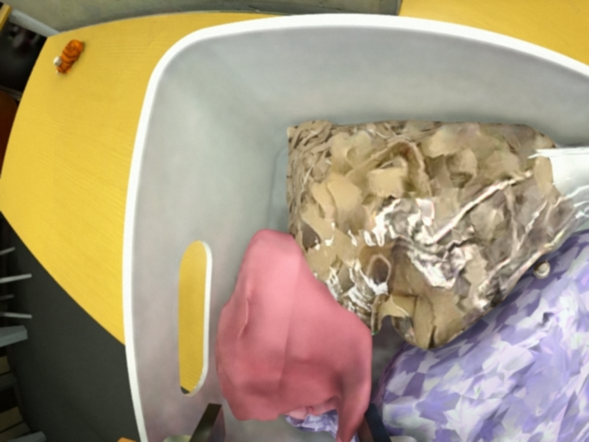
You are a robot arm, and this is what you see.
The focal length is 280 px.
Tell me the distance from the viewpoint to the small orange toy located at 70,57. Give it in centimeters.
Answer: 34.3 cm
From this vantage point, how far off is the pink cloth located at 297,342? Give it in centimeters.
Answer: 14.7 cm
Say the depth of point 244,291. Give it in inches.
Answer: 6.1 in
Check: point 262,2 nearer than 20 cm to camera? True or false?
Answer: false
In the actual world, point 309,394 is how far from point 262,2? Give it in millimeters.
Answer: 378 mm
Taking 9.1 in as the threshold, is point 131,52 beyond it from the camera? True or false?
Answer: true
